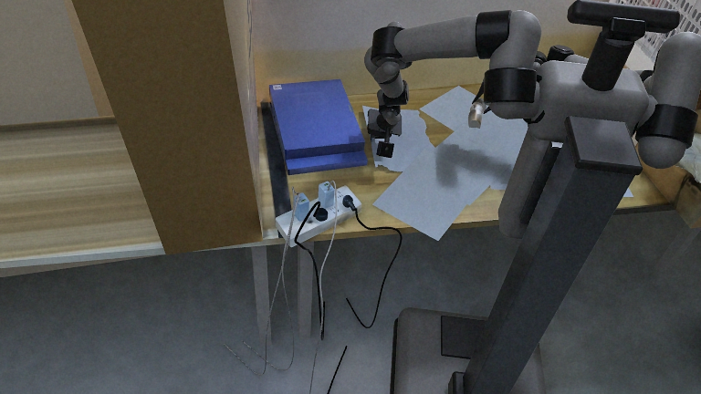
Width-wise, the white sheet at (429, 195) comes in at 0.21 m.
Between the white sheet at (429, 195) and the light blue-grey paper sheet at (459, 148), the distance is 0.24 m.
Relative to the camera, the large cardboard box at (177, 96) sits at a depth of 1.12 m.
